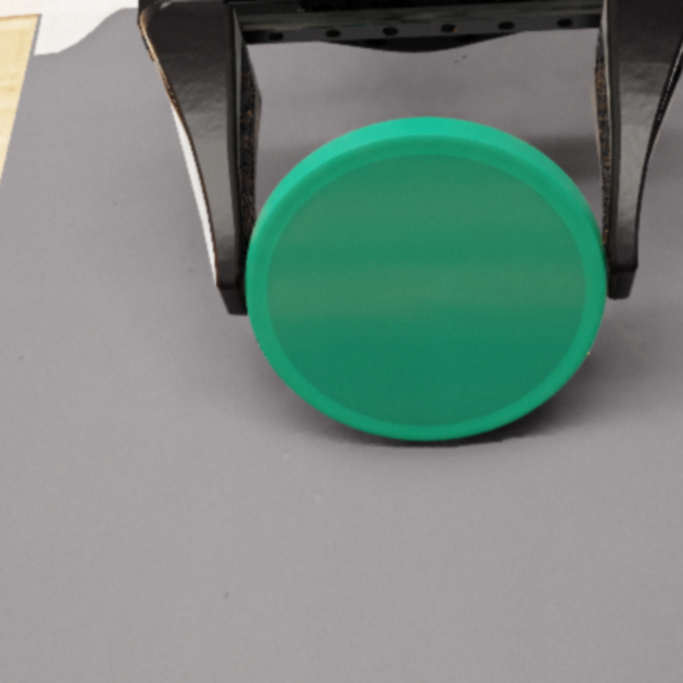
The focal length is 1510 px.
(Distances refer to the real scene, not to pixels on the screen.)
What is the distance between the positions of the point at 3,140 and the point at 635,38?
219 mm

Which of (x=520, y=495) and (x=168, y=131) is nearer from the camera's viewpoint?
(x=520, y=495)

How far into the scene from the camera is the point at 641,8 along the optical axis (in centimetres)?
36.1

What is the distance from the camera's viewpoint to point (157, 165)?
1.541 ft

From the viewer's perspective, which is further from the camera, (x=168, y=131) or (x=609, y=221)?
(x=168, y=131)

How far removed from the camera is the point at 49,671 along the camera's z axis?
0.352 meters

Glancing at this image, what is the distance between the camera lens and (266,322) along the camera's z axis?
36.7 cm

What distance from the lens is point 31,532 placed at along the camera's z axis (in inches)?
14.91

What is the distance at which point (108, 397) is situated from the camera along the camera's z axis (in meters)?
0.407

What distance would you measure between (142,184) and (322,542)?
0.147m

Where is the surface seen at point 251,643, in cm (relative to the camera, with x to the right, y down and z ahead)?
(-2.1, 7.1, 35.3)

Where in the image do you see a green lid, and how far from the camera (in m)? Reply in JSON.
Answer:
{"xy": [389, 338], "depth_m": 0.368}

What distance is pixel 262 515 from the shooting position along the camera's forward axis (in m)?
0.377

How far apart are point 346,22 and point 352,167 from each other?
0.209 ft

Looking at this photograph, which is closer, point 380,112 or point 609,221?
point 609,221

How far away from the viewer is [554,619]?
1.151ft

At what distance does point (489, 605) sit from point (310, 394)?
0.227 feet

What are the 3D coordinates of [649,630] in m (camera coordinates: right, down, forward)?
(0.071, 0.067, 0.347)
